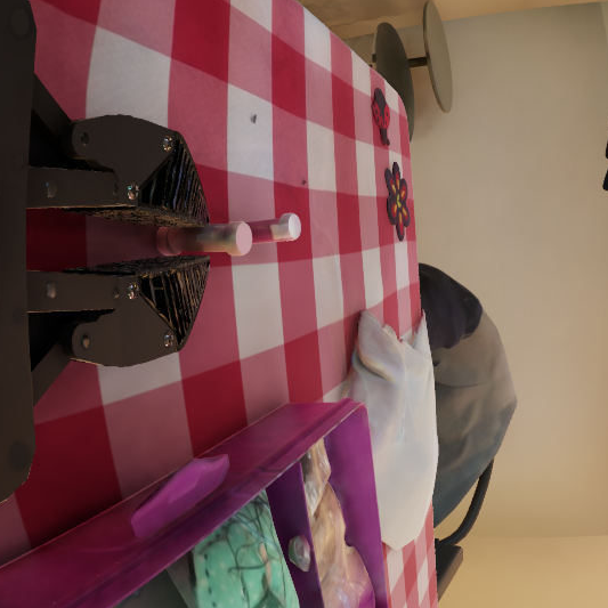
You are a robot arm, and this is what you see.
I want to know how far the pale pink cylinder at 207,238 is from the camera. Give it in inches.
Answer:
7.4 inches.
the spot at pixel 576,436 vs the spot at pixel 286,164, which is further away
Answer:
The spot at pixel 576,436.
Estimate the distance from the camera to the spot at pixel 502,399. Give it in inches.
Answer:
44.5 inches.
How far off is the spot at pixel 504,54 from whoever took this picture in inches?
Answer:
64.6 inches.
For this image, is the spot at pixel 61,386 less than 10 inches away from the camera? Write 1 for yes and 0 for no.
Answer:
1
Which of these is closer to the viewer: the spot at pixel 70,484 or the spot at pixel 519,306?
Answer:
The spot at pixel 70,484.
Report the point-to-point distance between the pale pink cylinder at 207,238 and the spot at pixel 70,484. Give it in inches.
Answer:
4.0 inches.
